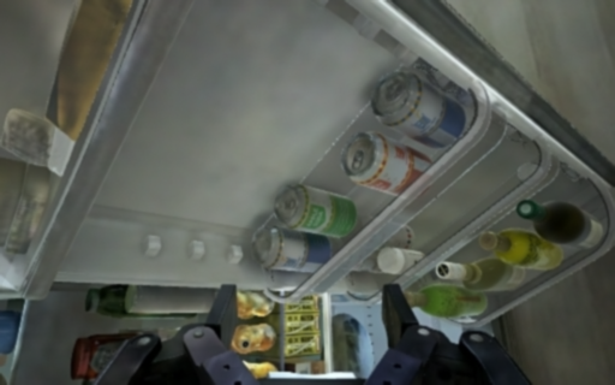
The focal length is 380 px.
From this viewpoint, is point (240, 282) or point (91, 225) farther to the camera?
point (240, 282)

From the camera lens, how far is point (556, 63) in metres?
1.439

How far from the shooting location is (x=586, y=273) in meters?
1.237

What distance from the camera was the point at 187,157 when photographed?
462 mm

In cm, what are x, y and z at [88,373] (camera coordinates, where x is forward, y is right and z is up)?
(66.9, -38.7, -31.9)

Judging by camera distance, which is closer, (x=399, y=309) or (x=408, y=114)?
(x=399, y=309)

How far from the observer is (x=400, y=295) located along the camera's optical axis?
0.178 metres

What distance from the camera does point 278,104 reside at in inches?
17.52

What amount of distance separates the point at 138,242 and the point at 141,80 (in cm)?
31.0

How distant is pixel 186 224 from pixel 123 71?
0.342 m

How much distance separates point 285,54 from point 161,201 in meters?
0.255

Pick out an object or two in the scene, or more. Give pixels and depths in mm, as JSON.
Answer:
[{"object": "green can", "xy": [317, 214], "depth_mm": 533}, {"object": "blue-white can", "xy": [441, 124], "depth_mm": 448}, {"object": "pale wine bottle", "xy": [490, 278], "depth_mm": 701}, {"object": "dark wine bottle", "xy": [581, 229], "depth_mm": 619}, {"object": "green bottle", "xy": [458, 300], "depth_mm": 751}]

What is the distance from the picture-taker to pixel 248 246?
610mm

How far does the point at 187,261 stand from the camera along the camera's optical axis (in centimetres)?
52.5

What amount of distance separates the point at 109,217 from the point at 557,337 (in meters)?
1.407

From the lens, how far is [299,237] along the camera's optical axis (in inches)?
22.67

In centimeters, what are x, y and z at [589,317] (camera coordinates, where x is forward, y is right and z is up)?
(120.9, 89.8, -39.6)

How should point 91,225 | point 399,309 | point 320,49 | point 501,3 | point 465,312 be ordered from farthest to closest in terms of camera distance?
point 501,3 → point 465,312 → point 91,225 → point 320,49 → point 399,309
